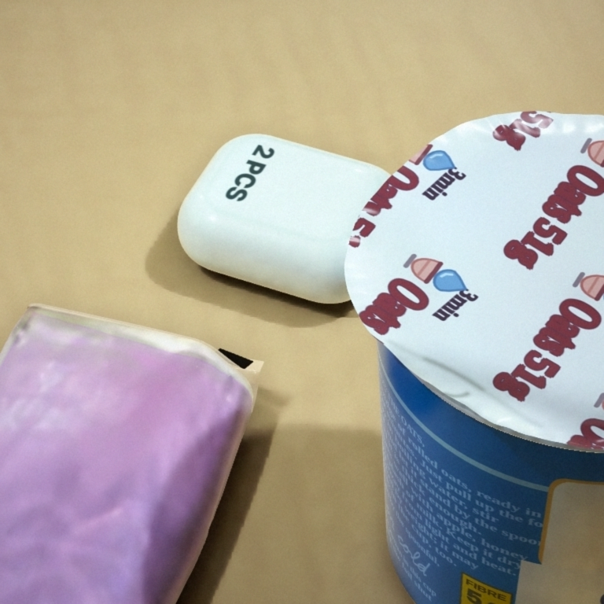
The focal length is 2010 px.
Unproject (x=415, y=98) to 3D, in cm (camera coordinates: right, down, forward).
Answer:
(3.2, -5.7, 56.8)

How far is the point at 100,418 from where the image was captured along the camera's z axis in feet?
1.471

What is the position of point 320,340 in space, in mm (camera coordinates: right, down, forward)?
(5, 9, 500)

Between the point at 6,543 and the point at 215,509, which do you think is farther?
the point at 215,509

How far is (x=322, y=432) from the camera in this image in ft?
1.568

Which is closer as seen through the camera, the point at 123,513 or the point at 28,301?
the point at 123,513

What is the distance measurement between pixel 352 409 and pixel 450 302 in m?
0.094

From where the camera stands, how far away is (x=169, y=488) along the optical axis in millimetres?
439

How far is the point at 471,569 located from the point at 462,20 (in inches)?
9.01

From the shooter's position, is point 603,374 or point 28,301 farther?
point 28,301

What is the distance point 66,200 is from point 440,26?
13.1 centimetres

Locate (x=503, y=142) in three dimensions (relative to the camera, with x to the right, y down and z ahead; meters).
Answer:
(0.043, -0.034, 0.427)

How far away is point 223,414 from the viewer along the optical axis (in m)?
0.460

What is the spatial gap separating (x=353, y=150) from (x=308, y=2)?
0.225 ft

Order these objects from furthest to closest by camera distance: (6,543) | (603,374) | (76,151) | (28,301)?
1. (76,151)
2. (28,301)
3. (6,543)
4. (603,374)

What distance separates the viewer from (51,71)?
0.573 meters

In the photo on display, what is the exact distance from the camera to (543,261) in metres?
0.405

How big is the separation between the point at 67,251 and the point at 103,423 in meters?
0.085

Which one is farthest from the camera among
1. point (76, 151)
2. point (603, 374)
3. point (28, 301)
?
point (76, 151)

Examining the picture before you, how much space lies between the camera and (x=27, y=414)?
0.450 m

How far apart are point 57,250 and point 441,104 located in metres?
0.120

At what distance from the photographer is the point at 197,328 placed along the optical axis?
0.502m

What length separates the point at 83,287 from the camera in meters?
0.511
